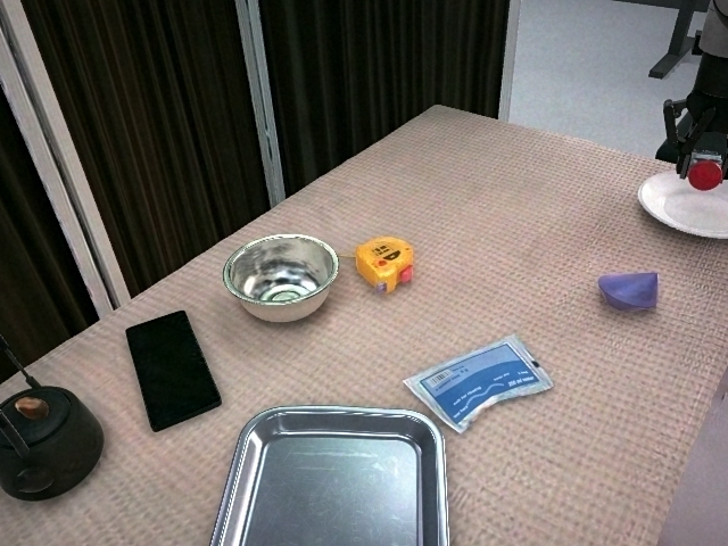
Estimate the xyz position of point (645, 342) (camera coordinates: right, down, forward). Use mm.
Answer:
(310, 77, 672)

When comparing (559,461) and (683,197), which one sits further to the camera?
(683,197)

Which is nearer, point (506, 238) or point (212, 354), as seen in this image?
point (212, 354)

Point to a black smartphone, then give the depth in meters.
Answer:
[175, 381], 0.640 meters

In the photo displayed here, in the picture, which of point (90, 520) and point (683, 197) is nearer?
point (90, 520)

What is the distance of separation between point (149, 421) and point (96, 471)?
6.3cm

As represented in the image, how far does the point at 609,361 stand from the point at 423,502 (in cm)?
26.7

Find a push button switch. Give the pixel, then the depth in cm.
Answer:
(700,168), 79.3 cm

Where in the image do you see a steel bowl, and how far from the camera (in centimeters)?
(267, 280), 77.0 centimeters

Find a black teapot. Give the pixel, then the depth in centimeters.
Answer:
(38, 481), 51.1 centimeters

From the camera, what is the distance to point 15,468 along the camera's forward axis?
1.696 ft

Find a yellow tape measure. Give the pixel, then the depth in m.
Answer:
(394,255), 0.763 m

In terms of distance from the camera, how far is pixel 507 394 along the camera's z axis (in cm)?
61.6

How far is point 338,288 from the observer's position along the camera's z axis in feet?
2.508

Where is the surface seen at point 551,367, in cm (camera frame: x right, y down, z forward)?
(19.9, 10.1, 64.8)

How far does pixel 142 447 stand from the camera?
0.586 meters

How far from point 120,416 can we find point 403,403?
0.286 meters

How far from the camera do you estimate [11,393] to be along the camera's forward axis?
646mm

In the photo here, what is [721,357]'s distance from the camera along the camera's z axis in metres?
0.651

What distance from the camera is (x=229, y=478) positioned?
1.755ft

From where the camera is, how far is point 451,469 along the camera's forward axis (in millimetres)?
556

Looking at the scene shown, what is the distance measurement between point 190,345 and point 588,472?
1.407 ft
